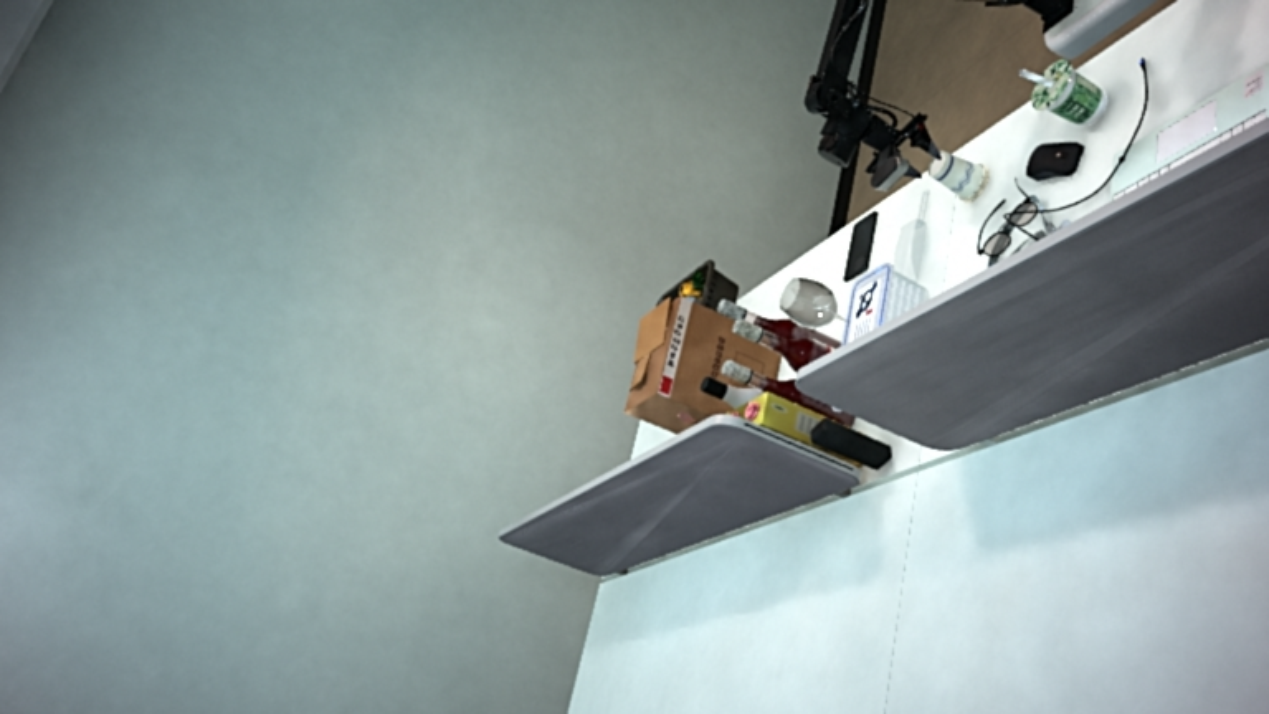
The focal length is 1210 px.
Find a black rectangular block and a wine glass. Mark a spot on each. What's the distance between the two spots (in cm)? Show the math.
Black rectangular block: pixel (868, 447), depth ≈ 225.9 cm
Wine glass: pixel (822, 311), depth ≈ 243.8 cm
Offset across the image ≈ 26.6 cm
Depth offset = 243.8 - 225.9 = 17.9 cm
Total distance = sqrt(offset across the image^2 + depth offset^2) = sqrt(26.6^2 + 17.9^2) = 32.1 cm
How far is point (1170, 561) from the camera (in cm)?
158.1
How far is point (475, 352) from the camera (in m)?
3.795
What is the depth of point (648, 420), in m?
2.861
